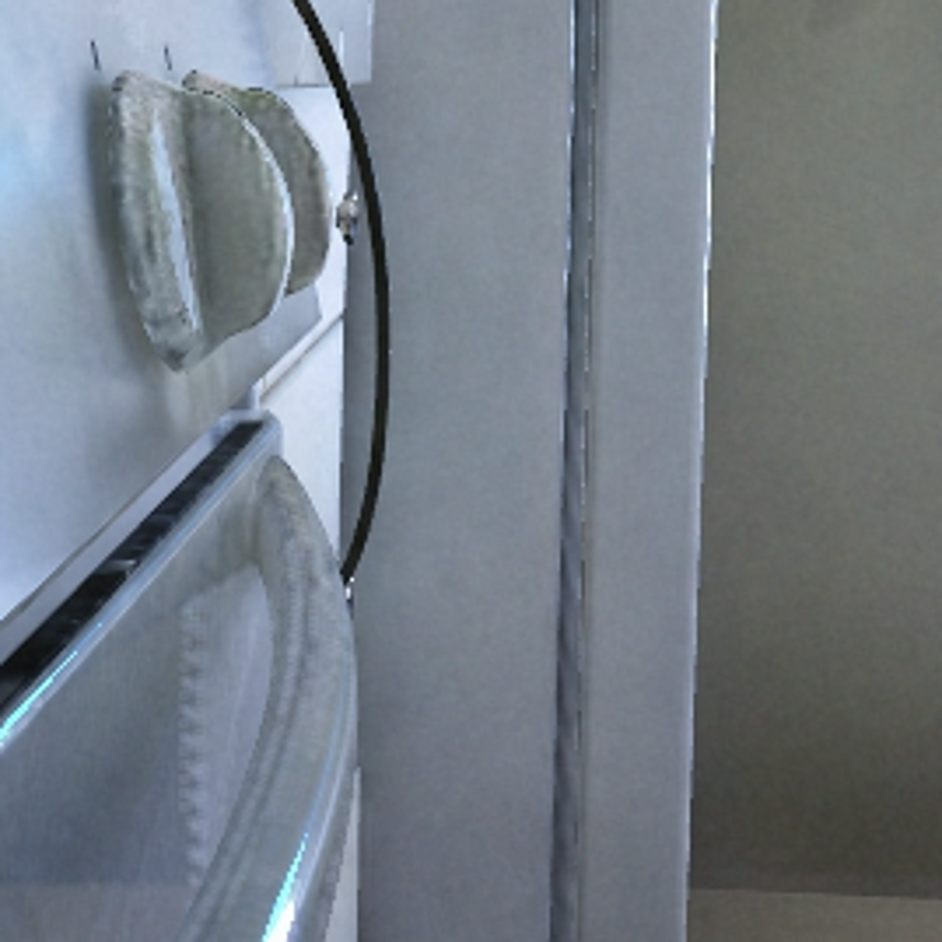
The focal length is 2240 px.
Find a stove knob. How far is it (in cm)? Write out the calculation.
Position in the image: (169, 201)
Edge pixels: (177, 84), (227, 335)
Size in the image = √((227 − 177)² + (335 − 84)²) = 256 px
Actual size ≈ 4.8 cm
Distance from the camera = focal length × actual size / size in the image = 2240 × 4.8 / 256 = 42.0 cm
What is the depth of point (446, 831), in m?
1.49
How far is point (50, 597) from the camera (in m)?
0.43
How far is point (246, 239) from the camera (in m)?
0.42
